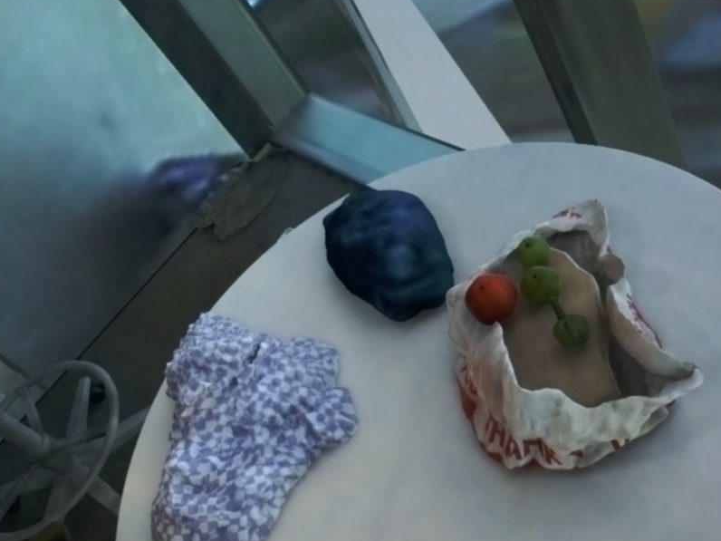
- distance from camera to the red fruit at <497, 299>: 112 cm
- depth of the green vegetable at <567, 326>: 106 cm
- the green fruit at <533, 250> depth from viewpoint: 116 cm
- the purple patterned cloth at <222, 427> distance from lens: 132 cm
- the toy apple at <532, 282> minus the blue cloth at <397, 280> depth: -18 cm
